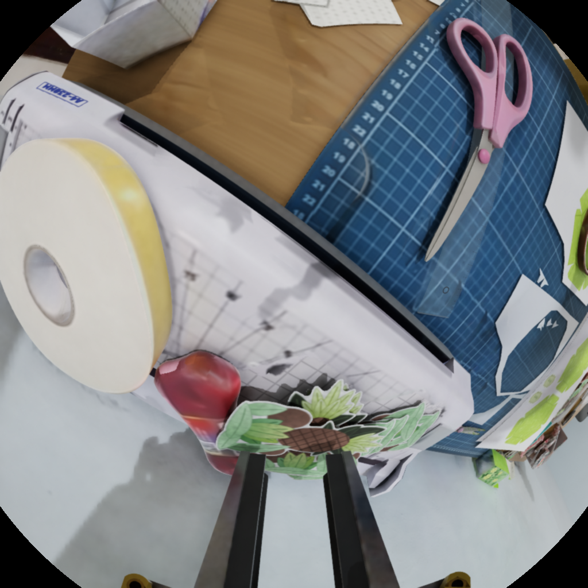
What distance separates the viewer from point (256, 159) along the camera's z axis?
0.125 meters

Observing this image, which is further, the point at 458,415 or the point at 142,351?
the point at 458,415

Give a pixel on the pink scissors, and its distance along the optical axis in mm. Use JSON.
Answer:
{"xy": [489, 109], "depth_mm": 88}

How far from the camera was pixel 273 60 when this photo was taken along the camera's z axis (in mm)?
96

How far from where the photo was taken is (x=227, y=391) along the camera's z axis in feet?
0.310

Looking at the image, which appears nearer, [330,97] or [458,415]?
[330,97]

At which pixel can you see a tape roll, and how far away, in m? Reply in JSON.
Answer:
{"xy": [52, 216], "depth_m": 0.053}

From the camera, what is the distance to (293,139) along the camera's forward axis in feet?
0.393

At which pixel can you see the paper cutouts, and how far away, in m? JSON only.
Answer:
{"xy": [282, 430], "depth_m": 0.103}

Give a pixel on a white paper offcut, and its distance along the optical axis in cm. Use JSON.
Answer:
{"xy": [509, 327], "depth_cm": 17.5}

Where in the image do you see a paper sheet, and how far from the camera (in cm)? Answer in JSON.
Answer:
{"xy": [500, 422], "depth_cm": 26.7}

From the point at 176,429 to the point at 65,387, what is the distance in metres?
0.087

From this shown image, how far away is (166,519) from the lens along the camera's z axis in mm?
92

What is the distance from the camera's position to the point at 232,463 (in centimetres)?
11.9

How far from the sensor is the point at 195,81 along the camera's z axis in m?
0.100

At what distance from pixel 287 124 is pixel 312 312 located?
0.103 metres

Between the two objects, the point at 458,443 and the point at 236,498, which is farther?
the point at 458,443

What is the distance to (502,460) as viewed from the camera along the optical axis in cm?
30.5

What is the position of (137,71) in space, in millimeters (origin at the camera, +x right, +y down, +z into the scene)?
(-99, -141, 90)

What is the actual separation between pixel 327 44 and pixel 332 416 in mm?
199

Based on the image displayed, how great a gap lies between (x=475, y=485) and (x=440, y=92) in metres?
0.565

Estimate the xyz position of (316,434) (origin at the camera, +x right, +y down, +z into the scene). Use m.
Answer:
(0.011, 0.068, 0.107)
